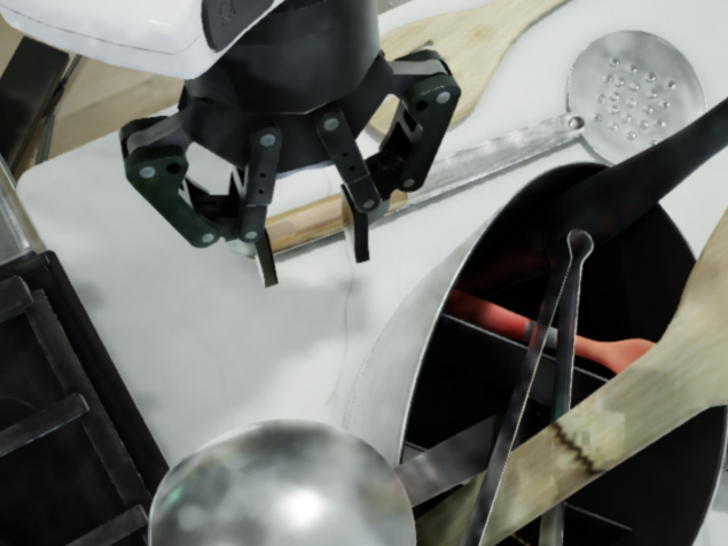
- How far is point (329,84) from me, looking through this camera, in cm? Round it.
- 29 cm
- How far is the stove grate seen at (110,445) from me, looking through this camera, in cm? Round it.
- 40 cm
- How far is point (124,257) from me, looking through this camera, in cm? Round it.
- 43 cm
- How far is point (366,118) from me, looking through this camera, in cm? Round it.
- 34 cm
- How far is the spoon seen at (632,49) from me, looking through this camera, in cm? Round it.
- 52 cm
